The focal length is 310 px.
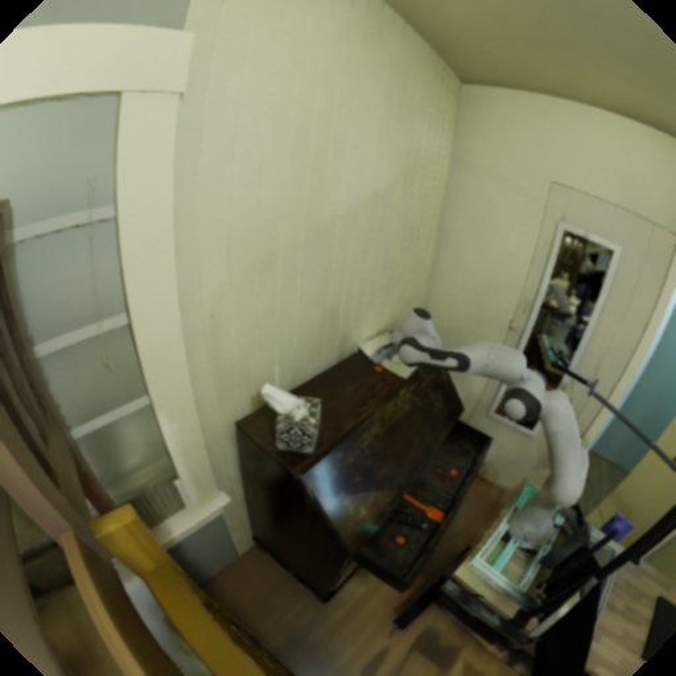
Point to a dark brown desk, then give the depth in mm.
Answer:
(358,479), 905 mm

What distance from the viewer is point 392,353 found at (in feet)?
3.856

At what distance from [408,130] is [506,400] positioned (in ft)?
3.561

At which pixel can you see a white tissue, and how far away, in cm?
[272,392], 78.2 cm

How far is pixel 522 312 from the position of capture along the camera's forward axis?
4.988 ft

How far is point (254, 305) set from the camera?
0.832 metres

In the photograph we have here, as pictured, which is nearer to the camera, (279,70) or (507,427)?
(279,70)

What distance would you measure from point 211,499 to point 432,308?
164.5cm

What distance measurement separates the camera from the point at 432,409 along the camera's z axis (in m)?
1.283

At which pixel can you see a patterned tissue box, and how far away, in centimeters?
[288, 436], 81.5 centimeters

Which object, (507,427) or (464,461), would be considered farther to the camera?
(507,427)

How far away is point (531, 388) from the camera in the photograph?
2.467 feet

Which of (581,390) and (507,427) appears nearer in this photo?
(581,390)

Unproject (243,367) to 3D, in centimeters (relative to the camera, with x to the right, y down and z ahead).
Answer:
(-28.3, 8.9, 89.3)

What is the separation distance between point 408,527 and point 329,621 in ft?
2.545

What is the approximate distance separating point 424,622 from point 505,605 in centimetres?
79.9

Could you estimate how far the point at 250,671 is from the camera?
200 mm

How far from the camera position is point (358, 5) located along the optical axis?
21.95 inches

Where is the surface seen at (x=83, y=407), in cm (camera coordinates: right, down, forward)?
(-55.8, 15.2, 50.5)

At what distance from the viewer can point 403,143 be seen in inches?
41.72
